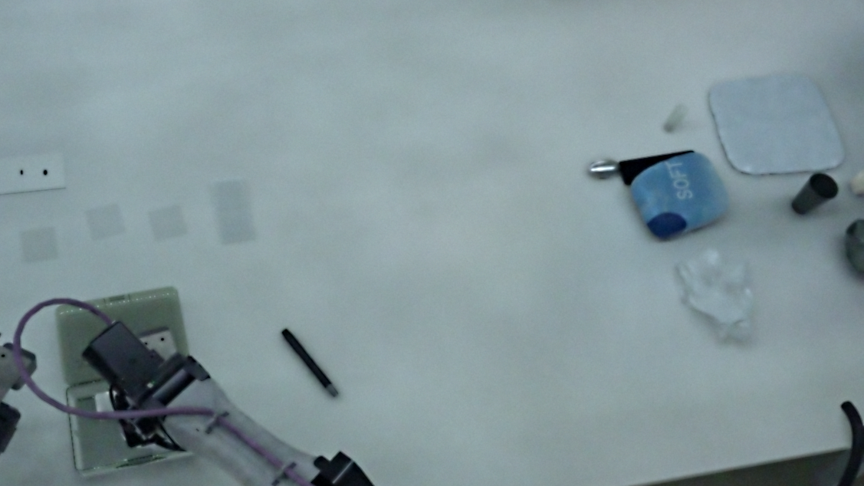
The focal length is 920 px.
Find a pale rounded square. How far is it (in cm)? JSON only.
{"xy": [763, 136], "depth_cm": 157.6}
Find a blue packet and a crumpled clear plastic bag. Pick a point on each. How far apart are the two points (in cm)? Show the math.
Blue packet: at (660, 201), depth ~ 144.6 cm
Crumpled clear plastic bag: at (715, 284), depth ~ 139.7 cm
Difference across the image ~ 14.6 cm
Depth difference = 144.6 - 139.7 = 4.9 cm
Straight-line distance = sqrt(difference across the image**2 + depth difference**2) = sqrt(14.6**2 + 4.9**2) = 15.4 cm
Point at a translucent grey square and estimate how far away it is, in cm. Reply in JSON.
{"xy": [43, 247], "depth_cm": 132.8}
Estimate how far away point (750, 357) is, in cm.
140.2
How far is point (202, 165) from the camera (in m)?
1.422
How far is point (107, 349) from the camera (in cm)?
94.2
